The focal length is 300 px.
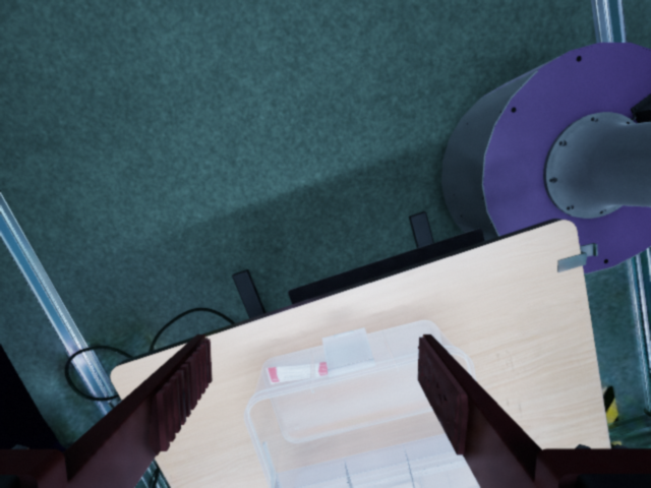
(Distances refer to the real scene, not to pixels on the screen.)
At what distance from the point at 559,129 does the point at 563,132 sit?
0.039 feet

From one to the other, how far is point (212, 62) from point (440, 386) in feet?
3.72

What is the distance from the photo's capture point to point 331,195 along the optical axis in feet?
3.48

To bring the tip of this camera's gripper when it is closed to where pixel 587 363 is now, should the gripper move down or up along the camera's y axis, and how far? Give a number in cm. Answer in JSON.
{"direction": "down", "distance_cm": 15.6}

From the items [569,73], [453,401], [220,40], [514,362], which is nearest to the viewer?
[453,401]

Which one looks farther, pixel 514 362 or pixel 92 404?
pixel 92 404

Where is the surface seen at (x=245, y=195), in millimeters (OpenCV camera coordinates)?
(-275, -167, 1051)

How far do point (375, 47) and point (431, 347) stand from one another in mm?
1084

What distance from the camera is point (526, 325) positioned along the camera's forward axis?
20.17 inches

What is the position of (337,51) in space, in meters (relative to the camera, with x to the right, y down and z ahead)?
(0.037, -0.613, 0.970)

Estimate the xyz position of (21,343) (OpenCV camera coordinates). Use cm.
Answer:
(-112.8, 36.8, 113.3)

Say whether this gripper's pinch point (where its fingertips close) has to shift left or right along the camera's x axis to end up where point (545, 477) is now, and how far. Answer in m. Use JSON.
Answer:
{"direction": "right", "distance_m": 0.049}

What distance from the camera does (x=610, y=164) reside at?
625 millimetres

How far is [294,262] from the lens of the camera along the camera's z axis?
1.10 metres

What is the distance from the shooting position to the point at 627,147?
599 mm

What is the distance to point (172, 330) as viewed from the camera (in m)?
1.14

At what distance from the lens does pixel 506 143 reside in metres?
0.74

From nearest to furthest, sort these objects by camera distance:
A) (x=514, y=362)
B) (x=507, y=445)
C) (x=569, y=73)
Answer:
(x=507, y=445), (x=514, y=362), (x=569, y=73)

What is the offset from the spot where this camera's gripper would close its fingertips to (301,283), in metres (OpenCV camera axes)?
(-0.083, 0.092, 0.982)

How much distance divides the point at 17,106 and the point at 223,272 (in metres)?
0.83

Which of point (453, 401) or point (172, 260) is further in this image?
point (172, 260)

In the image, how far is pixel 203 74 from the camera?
38.25 inches

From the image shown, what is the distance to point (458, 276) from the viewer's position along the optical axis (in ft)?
1.61

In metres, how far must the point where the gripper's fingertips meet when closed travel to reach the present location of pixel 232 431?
0.51

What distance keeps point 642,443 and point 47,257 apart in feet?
8.17

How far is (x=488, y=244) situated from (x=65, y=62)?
1.30 meters

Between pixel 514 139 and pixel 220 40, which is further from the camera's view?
pixel 220 40
